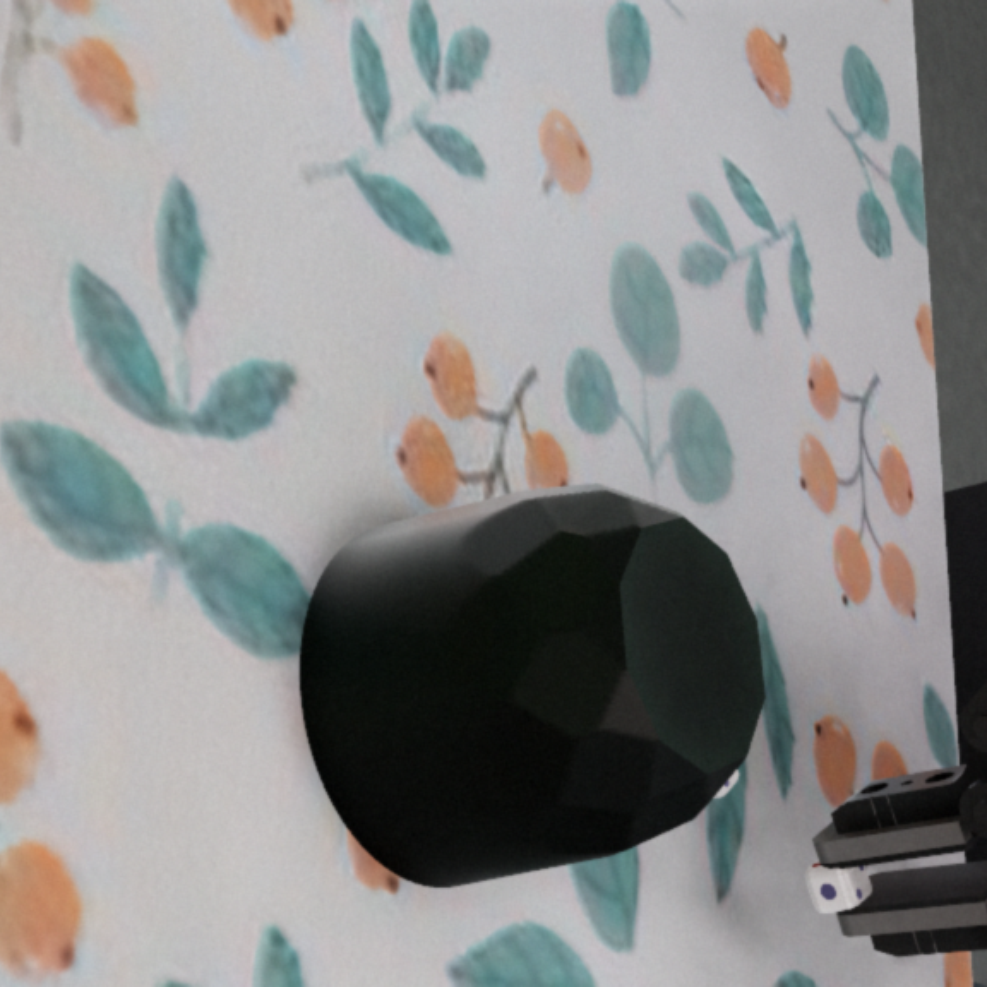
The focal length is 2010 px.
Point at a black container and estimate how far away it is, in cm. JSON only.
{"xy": [521, 758], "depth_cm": 36.5}
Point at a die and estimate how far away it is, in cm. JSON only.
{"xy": [840, 890], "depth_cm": 44.2}
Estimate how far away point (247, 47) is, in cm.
42.3
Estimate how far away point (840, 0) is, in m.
0.667
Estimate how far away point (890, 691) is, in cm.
57.9
